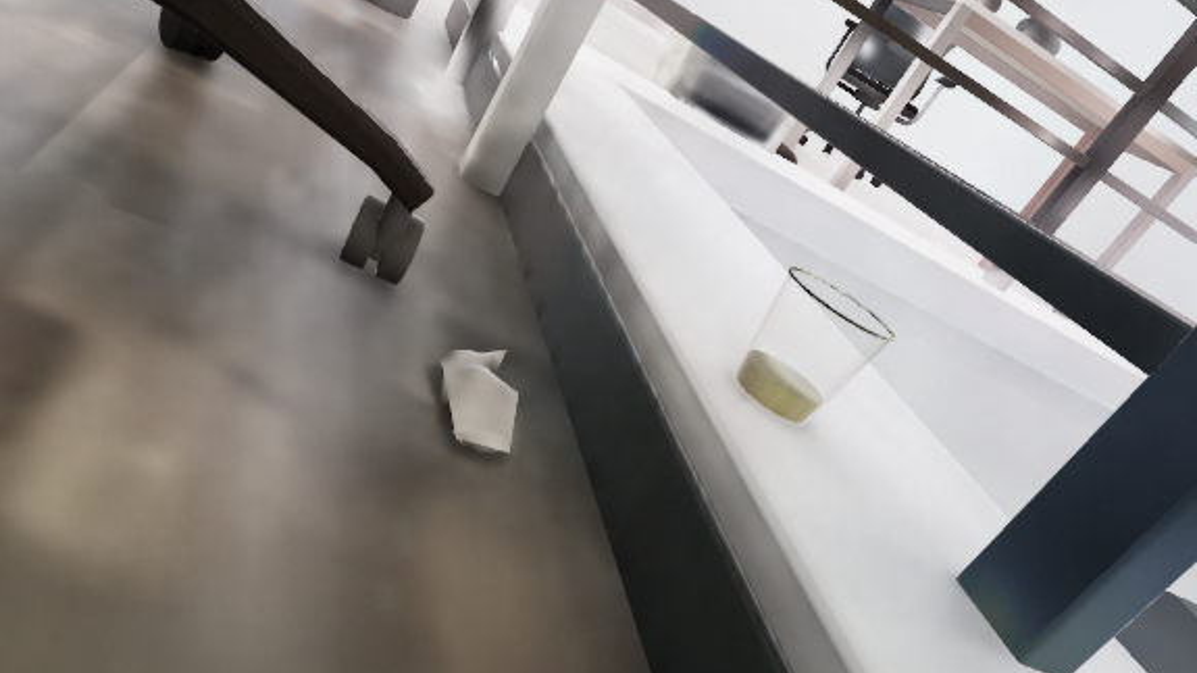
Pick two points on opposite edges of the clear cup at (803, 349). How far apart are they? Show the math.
Physical size ≈ 6.3 cm
Edges: (762, 322), (849, 381)
Size in the image = √((849 − 762)² + (381 − 322)²) = 105 px
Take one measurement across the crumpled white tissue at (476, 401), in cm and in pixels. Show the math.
Physical size ≈ 4.9 cm
Edges: (443, 401), (517, 401)
Size in the image = 517 − 443 = 74 px
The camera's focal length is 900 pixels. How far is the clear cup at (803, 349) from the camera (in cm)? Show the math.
Depth = focal length × physical size ÷ size in the image = 900 × 6.3 ÷ 105 = 54.0 cm
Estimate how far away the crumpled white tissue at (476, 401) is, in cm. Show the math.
Depth = focal length × physical size ÷ size in the image = 900 × 4.9 ÷ 74 = 59.6 cm
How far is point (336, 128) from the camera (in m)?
0.603
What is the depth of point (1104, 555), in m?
0.419
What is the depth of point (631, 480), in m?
0.545
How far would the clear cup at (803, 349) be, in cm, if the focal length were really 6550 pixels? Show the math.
Depth = focal length × physical size ÷ size in the image = 6550 × 6.3 ÷ 105 = 393.0 cm
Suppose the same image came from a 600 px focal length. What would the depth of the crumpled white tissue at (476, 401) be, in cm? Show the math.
Depth = focal length × physical size ÷ size in the image = 600 × 4.9 ÷ 74 = 39.7 cm
